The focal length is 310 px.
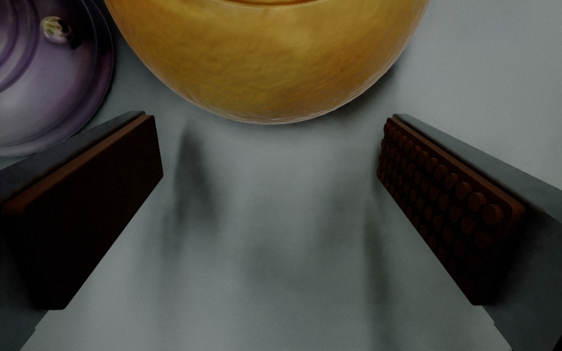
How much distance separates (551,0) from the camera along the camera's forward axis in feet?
0.428

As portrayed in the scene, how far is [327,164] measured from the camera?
121 millimetres

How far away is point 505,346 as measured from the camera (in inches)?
4.59

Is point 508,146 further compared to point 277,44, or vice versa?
point 508,146

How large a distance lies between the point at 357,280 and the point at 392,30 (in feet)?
0.284

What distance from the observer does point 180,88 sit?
0.086m

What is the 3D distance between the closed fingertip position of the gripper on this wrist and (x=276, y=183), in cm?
2.2

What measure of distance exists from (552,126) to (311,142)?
99mm

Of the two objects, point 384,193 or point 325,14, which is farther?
point 384,193

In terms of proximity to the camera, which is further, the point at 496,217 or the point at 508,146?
the point at 508,146

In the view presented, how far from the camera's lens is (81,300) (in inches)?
4.44

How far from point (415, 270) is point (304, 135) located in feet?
0.221

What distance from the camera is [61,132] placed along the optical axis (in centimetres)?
11.4

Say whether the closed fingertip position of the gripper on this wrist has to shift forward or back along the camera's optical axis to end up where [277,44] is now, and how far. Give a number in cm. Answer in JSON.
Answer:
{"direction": "back", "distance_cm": 3.9}

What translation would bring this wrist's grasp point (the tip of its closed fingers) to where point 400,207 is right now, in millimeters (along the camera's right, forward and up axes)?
(35, -23, -21)

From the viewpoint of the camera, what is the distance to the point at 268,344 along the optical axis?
0.373 ft

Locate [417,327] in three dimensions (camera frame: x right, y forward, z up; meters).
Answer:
(0.052, 0.116, -0.057)

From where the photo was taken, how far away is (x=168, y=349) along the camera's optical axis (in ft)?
0.368

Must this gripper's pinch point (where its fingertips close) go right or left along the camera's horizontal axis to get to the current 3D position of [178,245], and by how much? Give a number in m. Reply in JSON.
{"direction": "left", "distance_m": 0.035}

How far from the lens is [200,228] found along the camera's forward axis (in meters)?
0.117

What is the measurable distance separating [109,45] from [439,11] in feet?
0.441

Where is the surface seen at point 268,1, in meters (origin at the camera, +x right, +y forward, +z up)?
(-0.003, 0.061, 0.034)

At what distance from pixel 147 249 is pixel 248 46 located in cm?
8.6

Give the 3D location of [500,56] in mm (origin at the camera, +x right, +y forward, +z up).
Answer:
(91, 127, 49)

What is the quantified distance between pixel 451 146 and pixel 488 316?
0.295 ft
